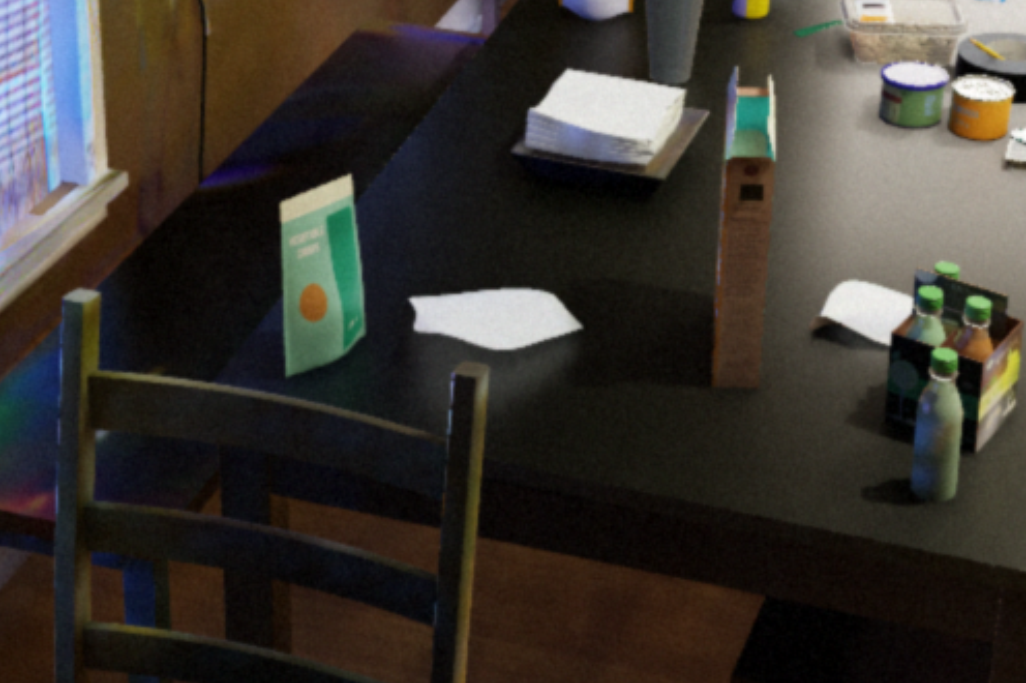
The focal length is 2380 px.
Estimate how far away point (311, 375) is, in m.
2.68
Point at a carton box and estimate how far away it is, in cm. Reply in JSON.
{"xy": [731, 265], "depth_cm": 261.0}
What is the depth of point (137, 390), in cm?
224.3
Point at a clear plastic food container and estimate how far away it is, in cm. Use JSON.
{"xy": [921, 27], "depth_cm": 347.0}
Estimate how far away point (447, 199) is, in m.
3.09
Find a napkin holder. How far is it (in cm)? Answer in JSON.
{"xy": [691, 119], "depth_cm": 324.9}
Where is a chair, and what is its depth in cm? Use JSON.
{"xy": [160, 402], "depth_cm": 224.4}
